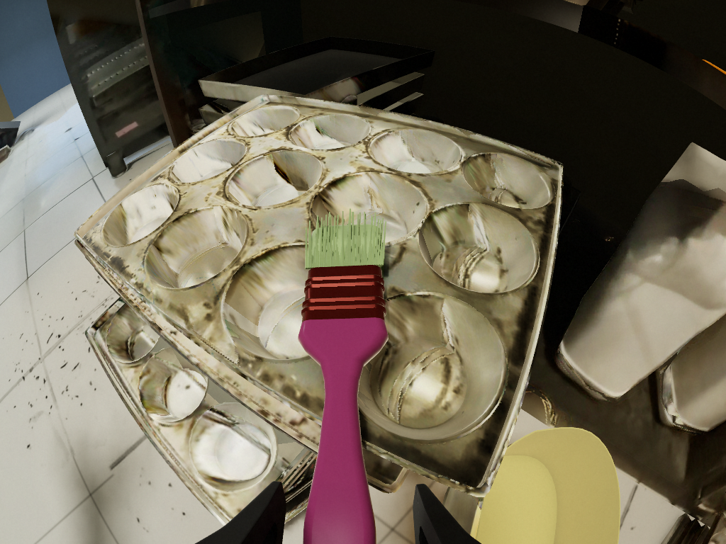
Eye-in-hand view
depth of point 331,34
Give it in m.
0.764

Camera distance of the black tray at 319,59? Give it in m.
0.649

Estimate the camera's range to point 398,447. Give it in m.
0.122

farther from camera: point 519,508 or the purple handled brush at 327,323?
point 519,508

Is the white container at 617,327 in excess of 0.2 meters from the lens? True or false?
True.

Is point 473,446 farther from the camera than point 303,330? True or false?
False.

